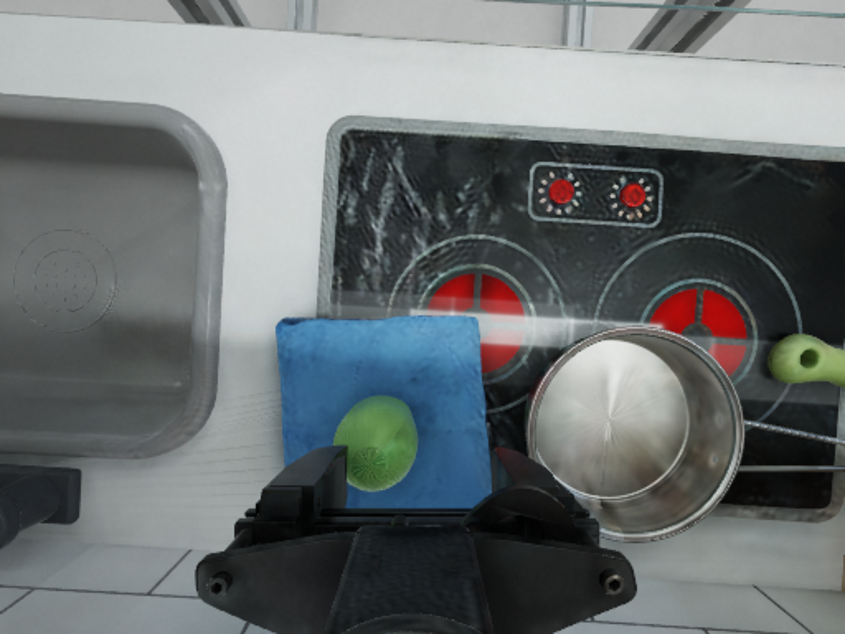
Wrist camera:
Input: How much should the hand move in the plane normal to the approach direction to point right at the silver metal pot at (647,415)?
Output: Move the gripper 116 mm to the right and 12 mm up.
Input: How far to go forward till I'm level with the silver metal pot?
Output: 57 mm forward.
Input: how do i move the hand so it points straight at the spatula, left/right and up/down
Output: Just 193 mm to the right and 40 mm up.
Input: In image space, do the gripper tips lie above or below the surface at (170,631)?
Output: In the image, the gripper tips are above the surface at (170,631).
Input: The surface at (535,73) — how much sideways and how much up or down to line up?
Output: Move the gripper 60 mm to the right and 187 mm up.
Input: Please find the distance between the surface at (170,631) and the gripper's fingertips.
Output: roughly 115 mm
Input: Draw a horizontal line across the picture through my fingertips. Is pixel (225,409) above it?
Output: Yes.
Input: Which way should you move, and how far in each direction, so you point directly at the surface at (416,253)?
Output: The move is 1 mm to the left and 94 mm up.
